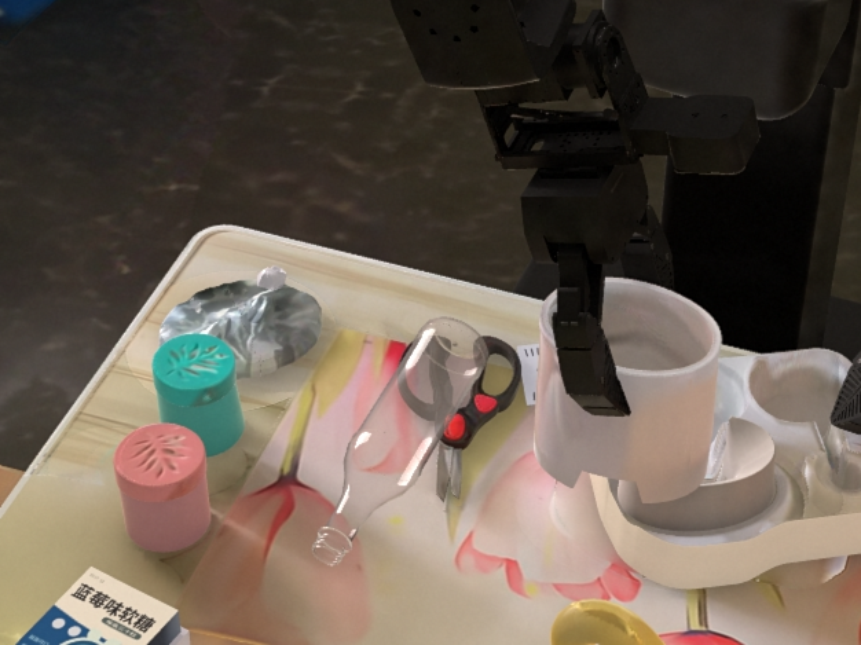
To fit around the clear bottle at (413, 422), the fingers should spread 0.06 metres.
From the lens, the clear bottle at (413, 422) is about 1.60 metres away.
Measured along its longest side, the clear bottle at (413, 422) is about 0.22 metres.
